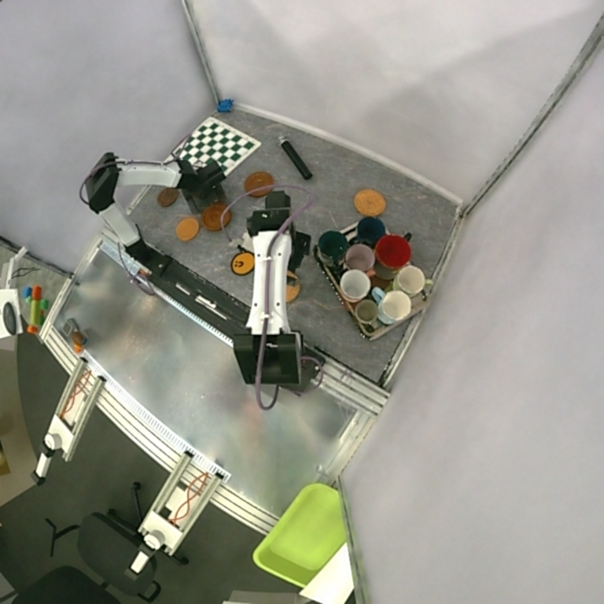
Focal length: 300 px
The Euclidean distance from the light blue cup at pixel (392,308) to the black floral mug at pixel (394,248) measures 19.0 centimeters.
In this image, the depth of the small gray olive cup at pixel (368,311) is roughly 89.1 centimeters.
The image puts the dark green cup at pixel (330,248) at a depth of 94.5 centimeters.
Measured in 3D, the distance from the peach pink cup at pixel (351,287) to pixel (409,182) is 47.3 centimeters.
The distance from pixel (64,433) to the dark green cup at pixel (330,248) is 119.0 centimeters.
